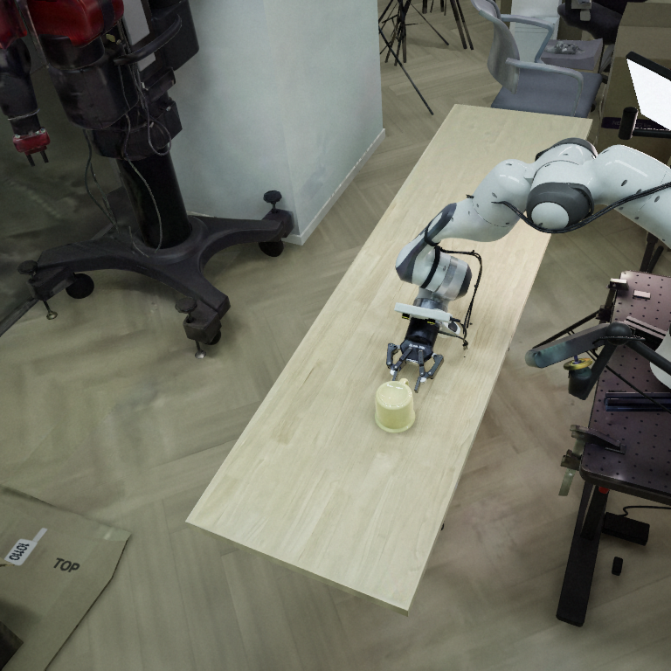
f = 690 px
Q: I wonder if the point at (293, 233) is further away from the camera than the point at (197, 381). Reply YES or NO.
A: YES
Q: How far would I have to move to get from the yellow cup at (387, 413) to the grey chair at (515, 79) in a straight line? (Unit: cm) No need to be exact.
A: 210 centimeters
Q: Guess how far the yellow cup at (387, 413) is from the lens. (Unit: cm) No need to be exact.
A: 155 centimeters
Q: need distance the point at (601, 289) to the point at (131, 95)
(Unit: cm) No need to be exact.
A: 197 centimeters
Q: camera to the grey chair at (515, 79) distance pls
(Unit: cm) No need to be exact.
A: 304 centimeters
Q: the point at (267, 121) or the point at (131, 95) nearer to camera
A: the point at (131, 95)
